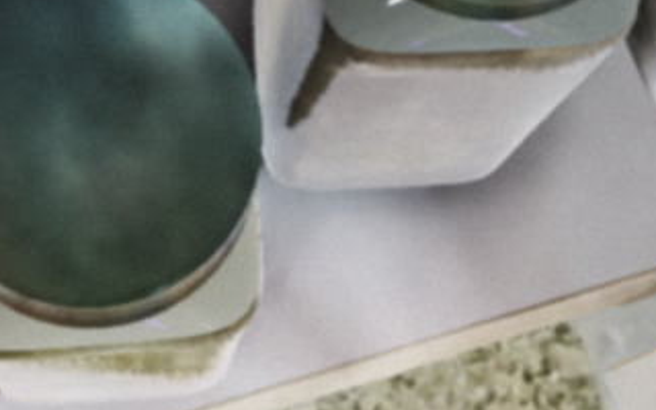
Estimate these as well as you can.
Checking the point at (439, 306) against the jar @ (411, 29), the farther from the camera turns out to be the point at (439, 306).
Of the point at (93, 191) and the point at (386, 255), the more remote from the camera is the point at (386, 255).
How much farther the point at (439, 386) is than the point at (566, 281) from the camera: 65.4 centimeters.
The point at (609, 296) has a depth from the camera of 35.1 centimeters.
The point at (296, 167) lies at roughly 29.9 centimeters from the camera.
